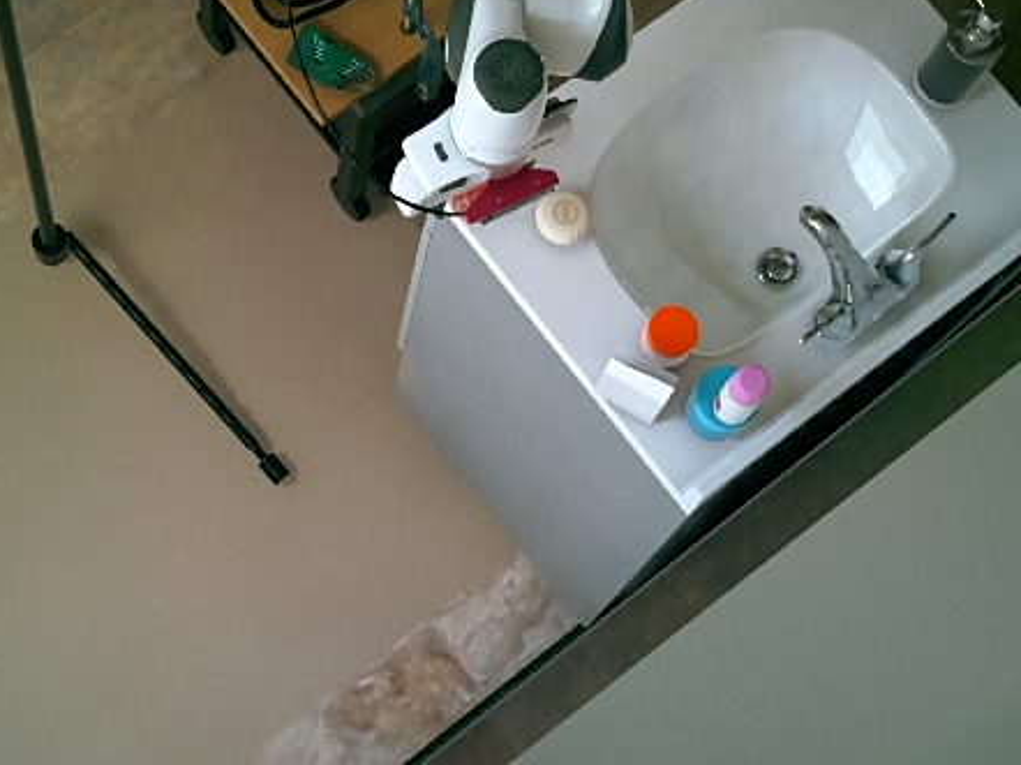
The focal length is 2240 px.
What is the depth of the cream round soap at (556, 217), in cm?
248.4
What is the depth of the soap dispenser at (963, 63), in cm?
243.3
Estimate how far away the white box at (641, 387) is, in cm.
233.7
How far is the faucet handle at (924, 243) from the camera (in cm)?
243.7
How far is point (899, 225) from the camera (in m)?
2.583
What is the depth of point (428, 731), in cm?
318.6
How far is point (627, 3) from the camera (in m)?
2.191
